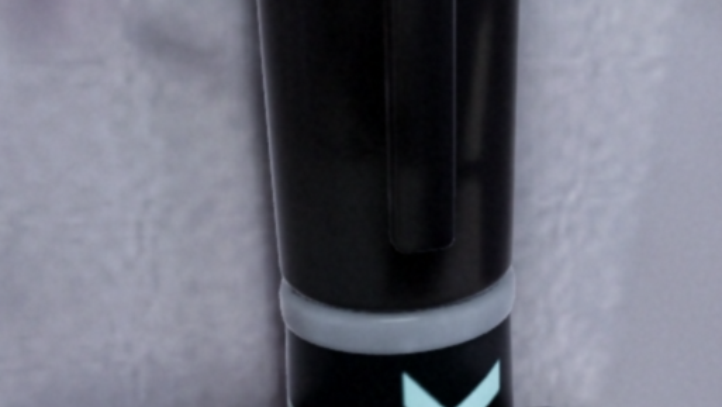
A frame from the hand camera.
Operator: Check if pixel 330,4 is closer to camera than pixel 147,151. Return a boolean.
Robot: True
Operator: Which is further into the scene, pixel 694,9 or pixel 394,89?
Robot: Pixel 694,9
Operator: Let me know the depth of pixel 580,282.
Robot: 5.1 in
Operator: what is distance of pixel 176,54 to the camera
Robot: 4.3 in
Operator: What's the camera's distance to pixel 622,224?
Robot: 5.1 in
